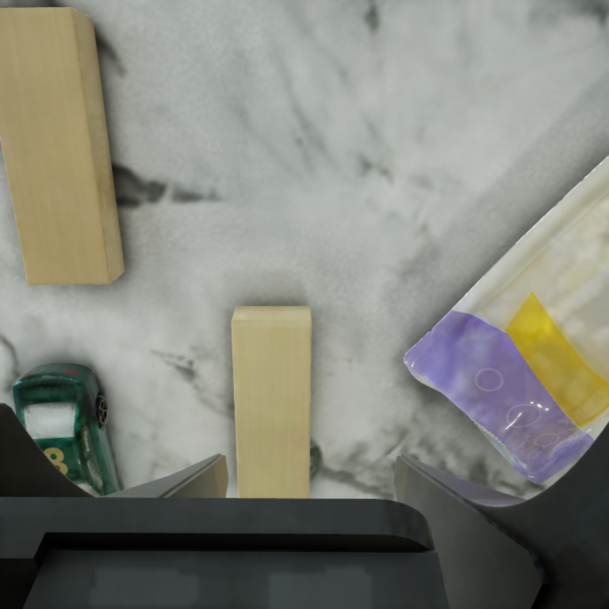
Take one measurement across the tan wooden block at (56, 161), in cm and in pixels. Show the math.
Physical size ≈ 7.4 cm
Opposite edges: (37, 7), (72, 284)
Apparent size = √((72 - 37)² + (284 - 7)²) = 279 px
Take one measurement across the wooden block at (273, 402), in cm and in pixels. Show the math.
Physical size ≈ 2.5 cm
Opposite edges: (234, 402), (310, 402)
Apparent size = 310 - 234 = 76 px
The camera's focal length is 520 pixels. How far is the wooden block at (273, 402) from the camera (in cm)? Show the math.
Distance from the camera = focal length × physical size / apparent size = 520 × 2.5 / 76 = 17.1 cm
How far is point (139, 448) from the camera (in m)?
0.20
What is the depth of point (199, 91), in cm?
15.5
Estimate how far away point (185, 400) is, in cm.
18.9
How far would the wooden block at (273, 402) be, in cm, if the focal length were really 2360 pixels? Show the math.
Distance from the camera = focal length × physical size / apparent size = 2360 × 2.5 / 76 = 77.6 cm
